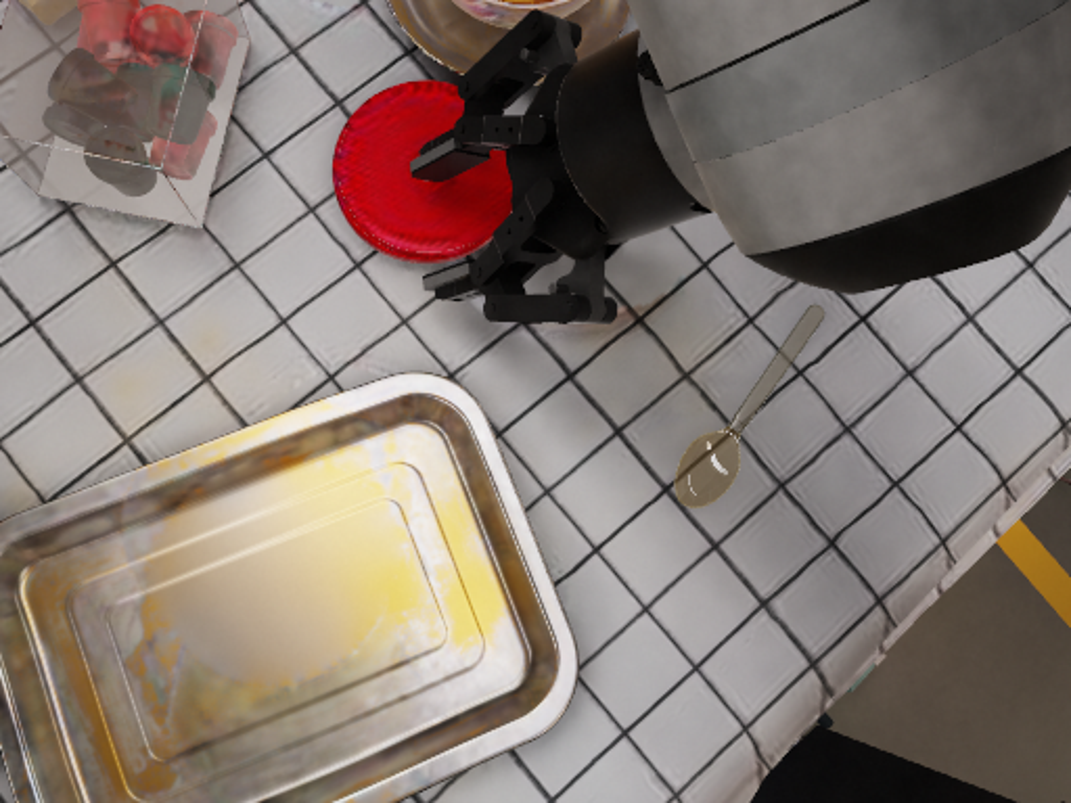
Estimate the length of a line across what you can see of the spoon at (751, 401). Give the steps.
Actual size ≈ 13.1 cm
Edges: (684, 504), (816, 305)
Apparent size = √((816 − 684)² + (504 − 305)²) = 239 px
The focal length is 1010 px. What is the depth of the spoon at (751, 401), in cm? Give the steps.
Distance = focal length × actual size ÷ apparent size = 1010 × 13.1 ÷ 239 = 55.4 cm
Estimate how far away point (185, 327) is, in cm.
50.9
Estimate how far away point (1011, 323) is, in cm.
55.2
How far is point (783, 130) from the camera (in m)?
0.223
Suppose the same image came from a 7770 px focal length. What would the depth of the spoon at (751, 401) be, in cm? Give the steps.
Distance = focal length × actual size ÷ apparent size = 7770 × 13.1 ÷ 239 = 425.9 cm
